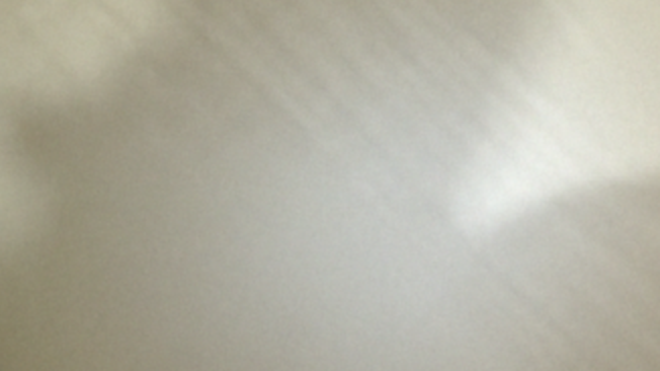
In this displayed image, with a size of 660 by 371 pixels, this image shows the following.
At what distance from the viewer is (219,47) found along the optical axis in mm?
291

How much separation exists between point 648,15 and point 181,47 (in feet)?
0.403

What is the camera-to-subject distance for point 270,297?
279 mm

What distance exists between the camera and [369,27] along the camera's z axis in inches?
12.06

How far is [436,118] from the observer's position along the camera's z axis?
1.006 ft

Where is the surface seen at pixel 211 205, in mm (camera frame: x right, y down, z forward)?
(-23, 4, 280)

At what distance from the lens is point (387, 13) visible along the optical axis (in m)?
0.309

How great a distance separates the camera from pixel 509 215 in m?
0.307

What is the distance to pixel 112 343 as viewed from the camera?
26.4 centimetres

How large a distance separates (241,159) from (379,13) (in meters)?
0.050

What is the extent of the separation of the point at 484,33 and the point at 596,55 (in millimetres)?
31

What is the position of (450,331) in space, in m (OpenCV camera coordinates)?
(0.026, 0.031, 0.293)

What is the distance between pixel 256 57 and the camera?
0.962 ft

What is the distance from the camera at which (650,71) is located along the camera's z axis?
0.335 m

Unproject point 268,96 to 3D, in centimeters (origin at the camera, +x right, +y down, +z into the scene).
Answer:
(-1.3, -1.9, 29.2)
